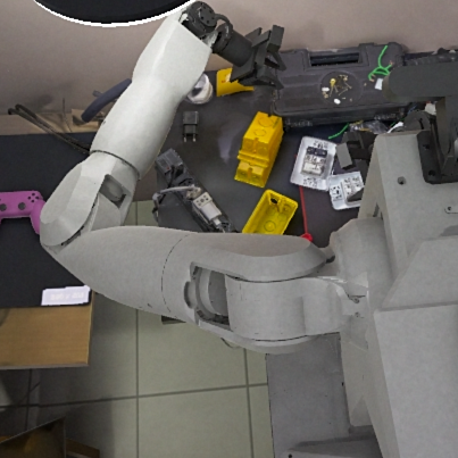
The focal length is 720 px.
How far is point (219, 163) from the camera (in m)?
1.586
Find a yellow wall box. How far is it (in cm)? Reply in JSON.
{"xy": [247, 172], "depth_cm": 152.8}
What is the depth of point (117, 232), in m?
0.995
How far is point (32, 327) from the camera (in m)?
1.445
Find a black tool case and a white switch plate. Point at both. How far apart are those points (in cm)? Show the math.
Black tool case: at (310, 100), depth ~ 158.5 cm
White switch plate: at (321, 150), depth ~ 156.7 cm
Difference in the image plane ~ 11.2 cm
Depth difference = 158.5 - 156.7 = 1.8 cm
Total distance = sqrt(difference in the image plane**2 + depth difference**2) = sqrt(11.2**2 + 1.8**2) = 11.3 cm
